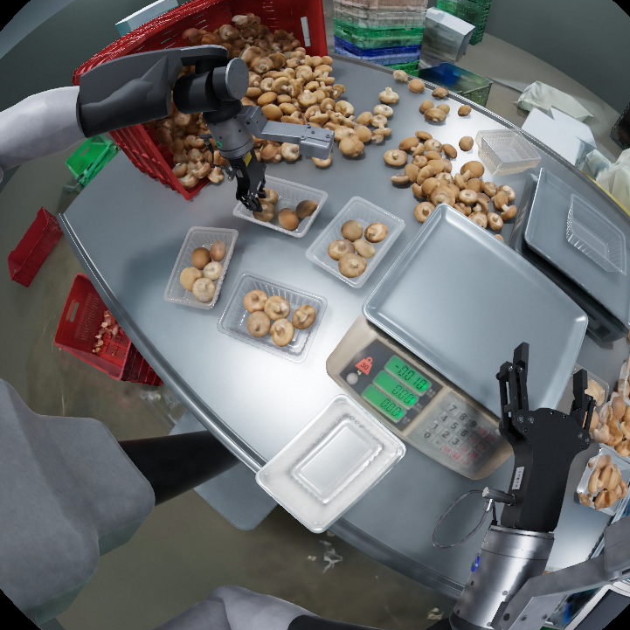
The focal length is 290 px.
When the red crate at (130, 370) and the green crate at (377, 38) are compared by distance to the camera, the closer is the red crate.
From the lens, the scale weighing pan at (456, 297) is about 39 cm away.
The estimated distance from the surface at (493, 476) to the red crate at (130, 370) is 127 cm.
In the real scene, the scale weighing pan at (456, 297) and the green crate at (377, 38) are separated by 196 cm, point to point.
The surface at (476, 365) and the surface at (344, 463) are 24 cm apart.
